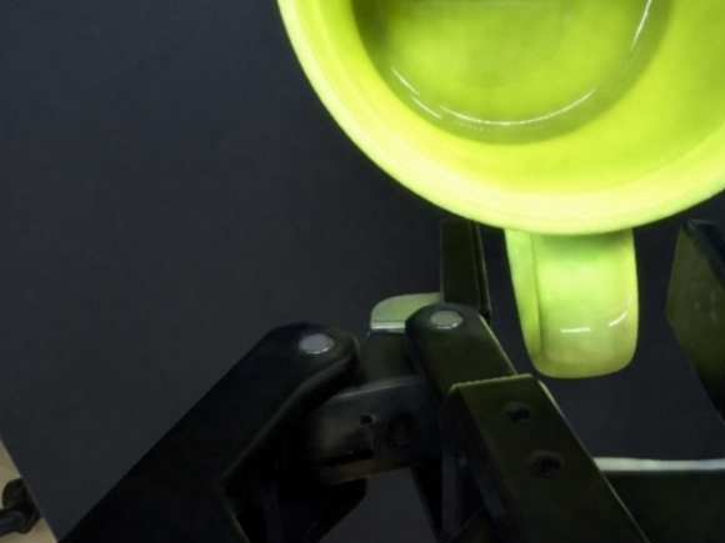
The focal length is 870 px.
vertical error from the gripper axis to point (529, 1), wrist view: up 1.6in
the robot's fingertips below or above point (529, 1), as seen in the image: below
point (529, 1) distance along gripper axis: 2.2in
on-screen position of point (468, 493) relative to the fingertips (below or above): below
